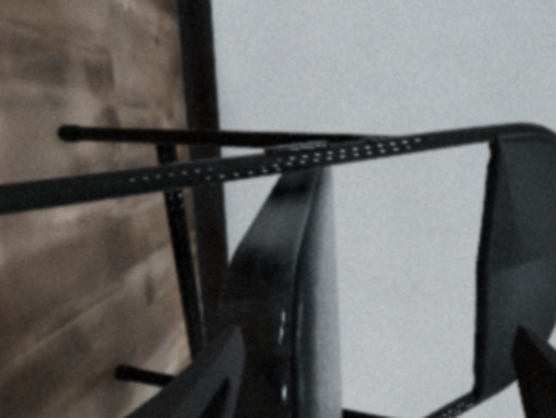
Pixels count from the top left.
Operator: Depth of point (201,279) from the viewer? A rough figure will do.
Robot: 118 cm
Operator: Guess how far point (194,26) is from the lens. A rough figure will do.
Robot: 106 cm
Operator: Is it point (547,279) or point (205,373) that's closer to the camera?
Robot: point (205,373)
